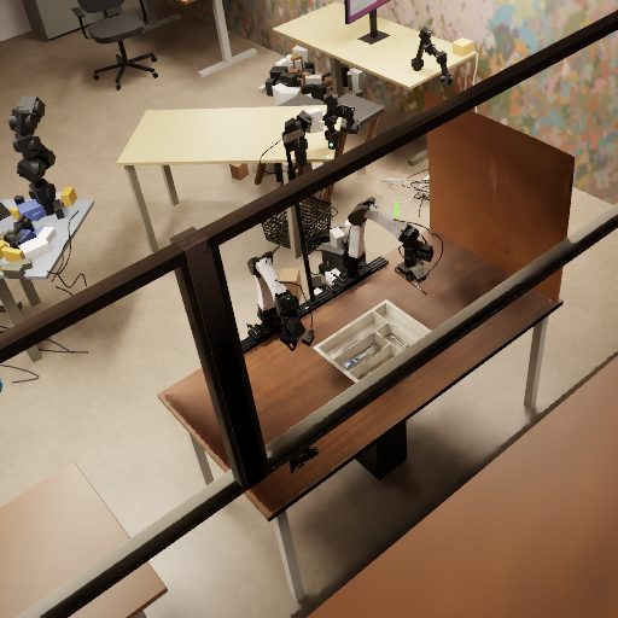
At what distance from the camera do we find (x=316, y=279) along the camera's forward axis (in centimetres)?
481.9

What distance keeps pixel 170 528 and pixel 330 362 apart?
3.872ft

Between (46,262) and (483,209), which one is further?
(46,262)

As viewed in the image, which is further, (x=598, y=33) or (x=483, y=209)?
(x=483, y=209)

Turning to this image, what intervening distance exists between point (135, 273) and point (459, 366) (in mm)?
1814

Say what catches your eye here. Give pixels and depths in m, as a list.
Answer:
- white compartment container [407,327]: 3.410 m

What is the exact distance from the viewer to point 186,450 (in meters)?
3.97

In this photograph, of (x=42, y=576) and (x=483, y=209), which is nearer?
(x=42, y=576)

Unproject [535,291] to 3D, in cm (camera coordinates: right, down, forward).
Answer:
(102.9, -8.0, 350.0)

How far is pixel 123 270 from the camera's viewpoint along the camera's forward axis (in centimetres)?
176.2

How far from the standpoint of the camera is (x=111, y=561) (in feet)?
7.45

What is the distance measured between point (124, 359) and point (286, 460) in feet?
7.42

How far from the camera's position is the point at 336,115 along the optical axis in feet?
14.69

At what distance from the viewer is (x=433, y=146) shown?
356.2 cm

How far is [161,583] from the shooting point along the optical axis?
2.63 metres

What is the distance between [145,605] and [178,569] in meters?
0.91

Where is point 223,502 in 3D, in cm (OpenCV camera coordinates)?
(-26.5, 60.3, 239.4)

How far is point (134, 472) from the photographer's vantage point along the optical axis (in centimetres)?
390.2
